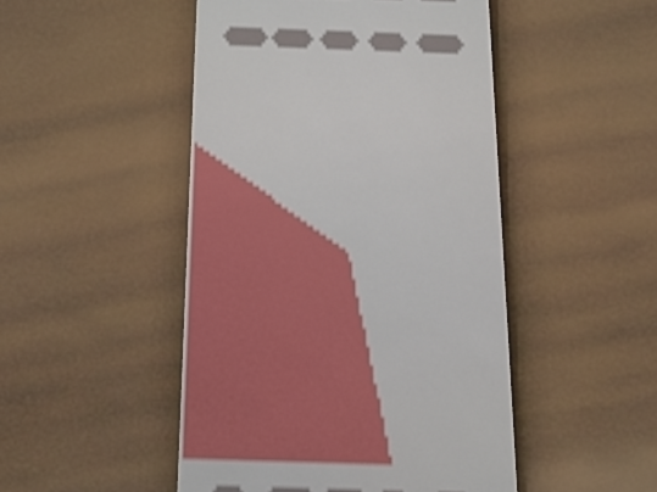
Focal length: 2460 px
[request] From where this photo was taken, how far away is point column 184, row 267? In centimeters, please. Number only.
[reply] 29.1
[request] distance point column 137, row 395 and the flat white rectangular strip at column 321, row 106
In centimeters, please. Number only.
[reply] 4.5
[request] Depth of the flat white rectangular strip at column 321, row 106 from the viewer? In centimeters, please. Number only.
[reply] 30.1
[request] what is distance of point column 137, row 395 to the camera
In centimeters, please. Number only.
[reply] 27.9
